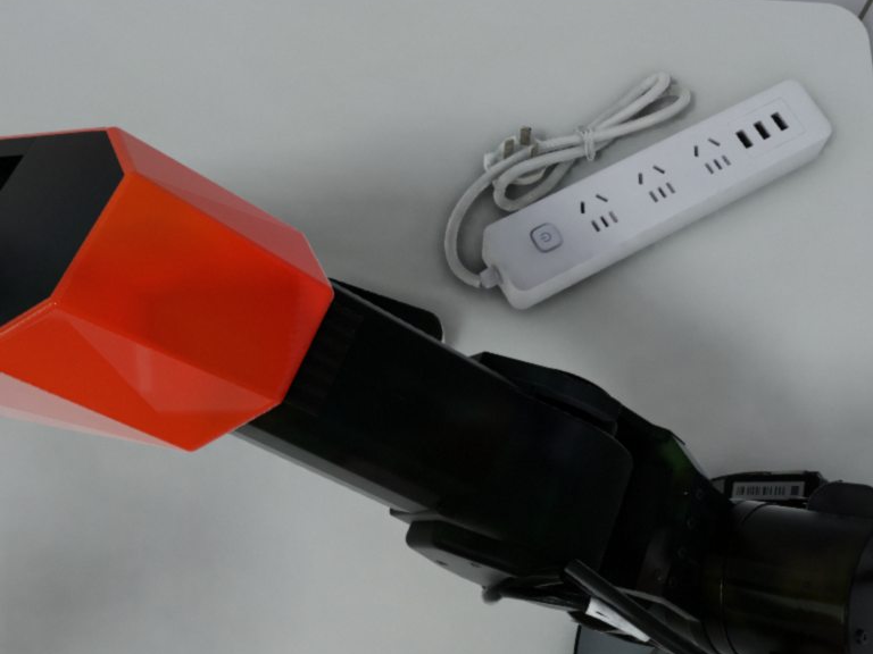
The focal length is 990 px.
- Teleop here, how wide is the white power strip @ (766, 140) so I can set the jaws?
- 0.055 meters
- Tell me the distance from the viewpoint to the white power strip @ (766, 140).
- 0.627 meters
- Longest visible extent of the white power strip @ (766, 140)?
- 0.246 meters
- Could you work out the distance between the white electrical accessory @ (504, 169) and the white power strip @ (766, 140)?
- 0.168 meters
